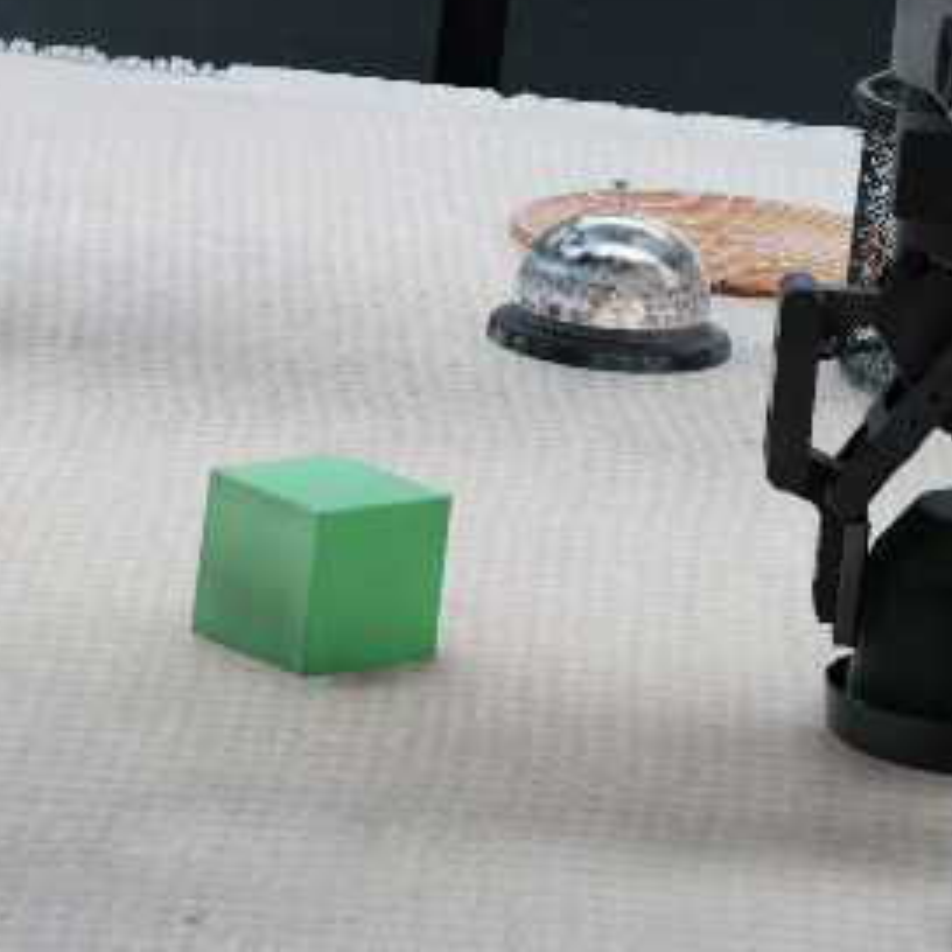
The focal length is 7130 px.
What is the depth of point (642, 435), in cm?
237.1
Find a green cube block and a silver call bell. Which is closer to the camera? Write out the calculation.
Green cube block: pixel (355, 593), depth ~ 204.9 cm
Silver call bell: pixel (582, 316), depth ~ 245.9 cm
Compare the depths: 204.9 < 245.9
Closer to the camera: green cube block
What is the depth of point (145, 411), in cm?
232.6
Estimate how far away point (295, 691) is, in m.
2.029
